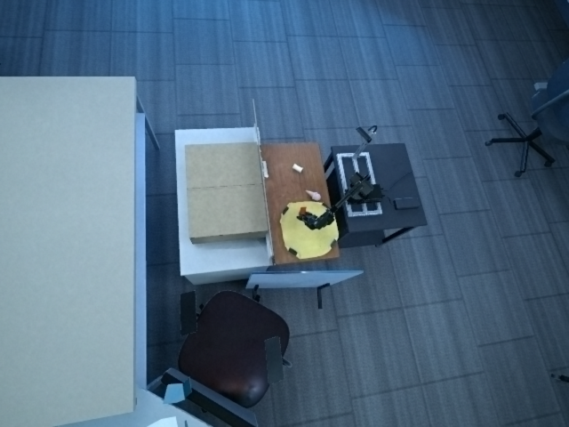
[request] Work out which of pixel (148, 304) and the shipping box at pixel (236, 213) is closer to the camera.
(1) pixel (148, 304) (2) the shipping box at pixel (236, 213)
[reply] 2
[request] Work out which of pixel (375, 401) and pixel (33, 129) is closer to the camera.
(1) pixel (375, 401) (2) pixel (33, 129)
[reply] 2
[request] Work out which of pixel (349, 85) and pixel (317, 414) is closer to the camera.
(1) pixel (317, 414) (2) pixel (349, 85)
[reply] 1
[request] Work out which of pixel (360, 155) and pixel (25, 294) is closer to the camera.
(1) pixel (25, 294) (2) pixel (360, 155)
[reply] 1
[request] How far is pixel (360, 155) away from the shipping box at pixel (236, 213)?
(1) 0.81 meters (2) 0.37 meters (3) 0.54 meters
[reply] 1
